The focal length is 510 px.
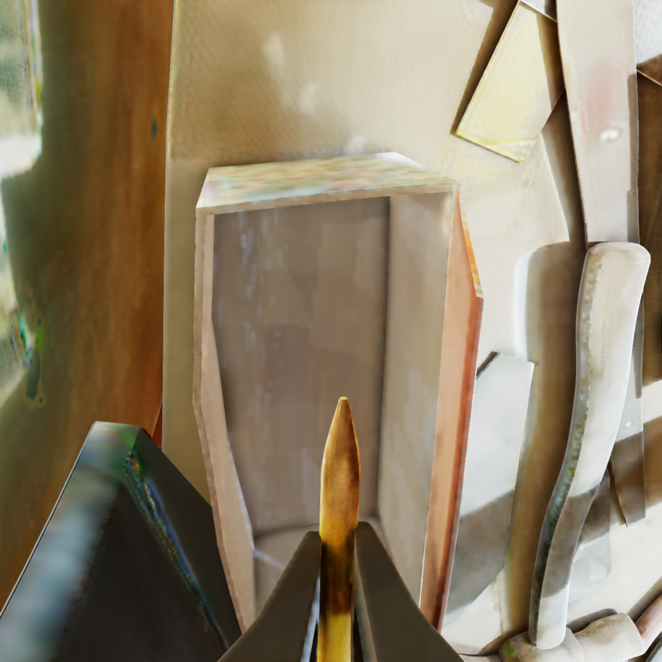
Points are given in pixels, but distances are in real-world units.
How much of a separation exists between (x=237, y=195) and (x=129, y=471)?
11.3 centimetres

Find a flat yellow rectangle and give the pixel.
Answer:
(526, 76)

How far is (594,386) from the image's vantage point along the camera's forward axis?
227mm

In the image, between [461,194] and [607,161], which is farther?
[607,161]

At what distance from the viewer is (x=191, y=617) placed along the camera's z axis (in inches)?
7.17

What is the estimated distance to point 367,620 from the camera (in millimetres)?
70

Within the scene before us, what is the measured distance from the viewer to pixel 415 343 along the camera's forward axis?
0.171 metres

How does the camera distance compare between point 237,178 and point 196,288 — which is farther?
point 237,178

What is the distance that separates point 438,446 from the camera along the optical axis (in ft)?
0.362

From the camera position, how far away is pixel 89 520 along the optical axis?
163 mm

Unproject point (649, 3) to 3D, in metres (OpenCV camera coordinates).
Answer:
(0.105, -0.109, 0.170)

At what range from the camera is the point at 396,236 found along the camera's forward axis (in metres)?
0.182

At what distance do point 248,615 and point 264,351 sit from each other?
0.103m

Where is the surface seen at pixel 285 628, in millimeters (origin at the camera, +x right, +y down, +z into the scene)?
(-6, 40, 70)

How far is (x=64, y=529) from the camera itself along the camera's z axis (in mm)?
160

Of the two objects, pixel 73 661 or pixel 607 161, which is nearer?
pixel 73 661

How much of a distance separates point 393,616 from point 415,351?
0.110 meters

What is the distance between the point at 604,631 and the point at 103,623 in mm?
330
